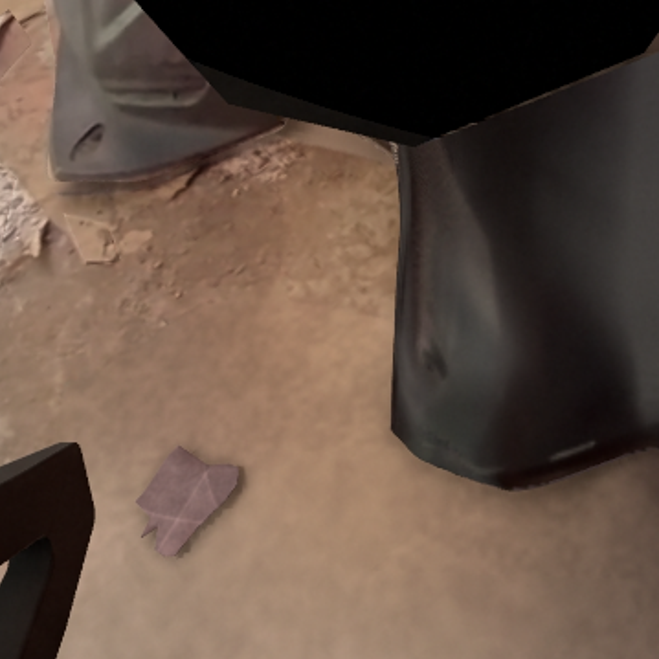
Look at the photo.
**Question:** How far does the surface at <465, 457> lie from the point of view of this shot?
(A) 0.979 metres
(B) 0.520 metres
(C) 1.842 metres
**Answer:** (B) 0.520 metres

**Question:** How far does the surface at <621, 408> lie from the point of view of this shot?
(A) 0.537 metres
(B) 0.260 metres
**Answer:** (A) 0.537 metres

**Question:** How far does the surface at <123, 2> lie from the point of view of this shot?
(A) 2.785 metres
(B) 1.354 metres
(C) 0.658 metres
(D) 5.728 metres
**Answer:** (C) 0.658 metres

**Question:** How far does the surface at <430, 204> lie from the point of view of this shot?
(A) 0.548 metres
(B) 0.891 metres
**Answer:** (A) 0.548 metres

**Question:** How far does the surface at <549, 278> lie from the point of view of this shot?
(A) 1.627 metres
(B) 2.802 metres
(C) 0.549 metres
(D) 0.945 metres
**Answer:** (C) 0.549 metres

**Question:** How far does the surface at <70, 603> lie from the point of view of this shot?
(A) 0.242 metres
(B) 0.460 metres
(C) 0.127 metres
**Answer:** (C) 0.127 metres

